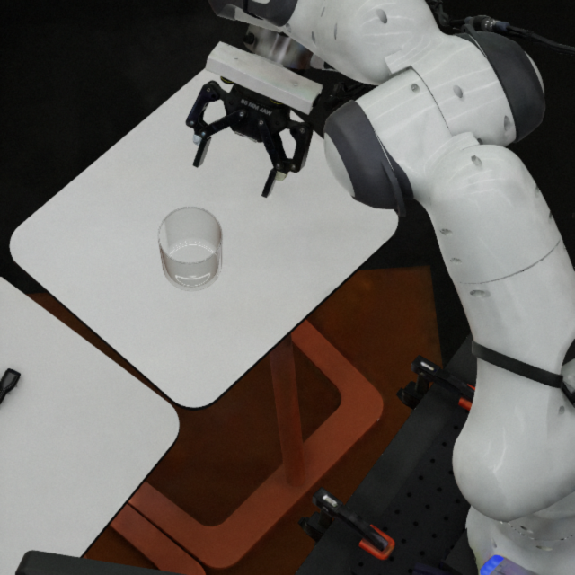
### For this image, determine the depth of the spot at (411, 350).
3.13 m

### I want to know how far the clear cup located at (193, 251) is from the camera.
2.50 m

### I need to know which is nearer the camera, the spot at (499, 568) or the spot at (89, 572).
The spot at (89, 572)

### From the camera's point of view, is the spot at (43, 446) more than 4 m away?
No

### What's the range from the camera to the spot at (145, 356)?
2.44 m

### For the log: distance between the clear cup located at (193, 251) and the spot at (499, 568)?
0.64 m

